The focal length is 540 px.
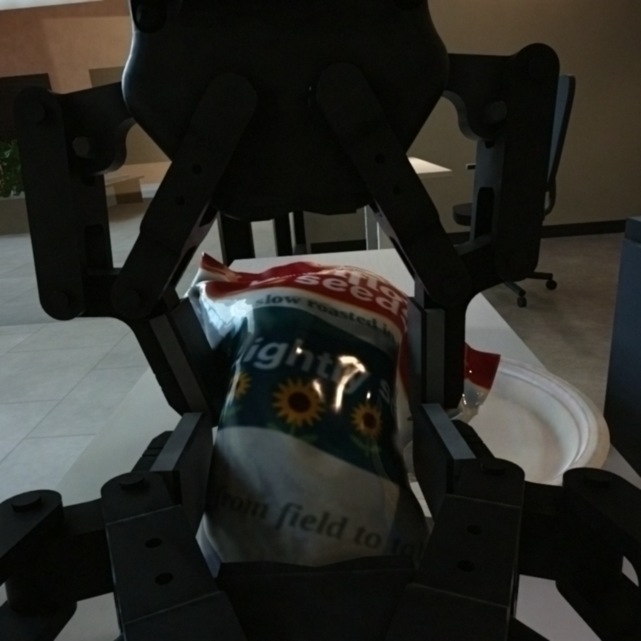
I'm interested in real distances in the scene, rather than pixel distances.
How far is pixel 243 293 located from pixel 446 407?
7.4 centimetres

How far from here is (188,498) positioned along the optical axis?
12.3 centimetres

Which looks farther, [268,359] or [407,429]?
[407,429]

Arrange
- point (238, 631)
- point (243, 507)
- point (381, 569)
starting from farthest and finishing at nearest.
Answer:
point (243, 507) > point (381, 569) > point (238, 631)

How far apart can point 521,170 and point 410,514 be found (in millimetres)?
92

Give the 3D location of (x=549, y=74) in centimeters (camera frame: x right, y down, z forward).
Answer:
(5.7, -6.1, 13.4)

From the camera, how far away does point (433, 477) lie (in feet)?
0.430

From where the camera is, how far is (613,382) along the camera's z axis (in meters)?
0.656

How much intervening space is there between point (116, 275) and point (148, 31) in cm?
6.3

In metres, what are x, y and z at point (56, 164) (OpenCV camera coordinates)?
(-0.067, -0.040, 0.136)

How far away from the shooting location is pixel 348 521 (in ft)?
0.401

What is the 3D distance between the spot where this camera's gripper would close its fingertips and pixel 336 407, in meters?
0.020

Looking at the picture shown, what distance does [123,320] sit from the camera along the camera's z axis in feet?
0.498

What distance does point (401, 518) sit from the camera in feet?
0.415

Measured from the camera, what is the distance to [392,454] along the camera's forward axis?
0.468 ft

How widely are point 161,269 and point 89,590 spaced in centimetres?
7.7

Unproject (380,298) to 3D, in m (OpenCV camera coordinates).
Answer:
(0.021, -0.008, 0.187)

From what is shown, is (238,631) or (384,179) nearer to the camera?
(238,631)

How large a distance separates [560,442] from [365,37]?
32.6 cm

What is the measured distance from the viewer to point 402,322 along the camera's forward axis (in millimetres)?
183

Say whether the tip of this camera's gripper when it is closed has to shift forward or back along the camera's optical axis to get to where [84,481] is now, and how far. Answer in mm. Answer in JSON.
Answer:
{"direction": "forward", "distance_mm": 224}

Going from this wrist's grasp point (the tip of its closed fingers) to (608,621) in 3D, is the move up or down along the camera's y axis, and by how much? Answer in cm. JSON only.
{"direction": "down", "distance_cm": 1.8}

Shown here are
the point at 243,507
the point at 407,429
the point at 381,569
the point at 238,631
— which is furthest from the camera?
the point at 407,429

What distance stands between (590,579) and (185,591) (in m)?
0.078

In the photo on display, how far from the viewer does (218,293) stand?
18.3cm

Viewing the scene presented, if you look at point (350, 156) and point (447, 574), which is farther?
point (350, 156)

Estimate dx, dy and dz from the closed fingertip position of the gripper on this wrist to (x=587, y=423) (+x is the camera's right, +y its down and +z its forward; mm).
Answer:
(178, 33, 201)
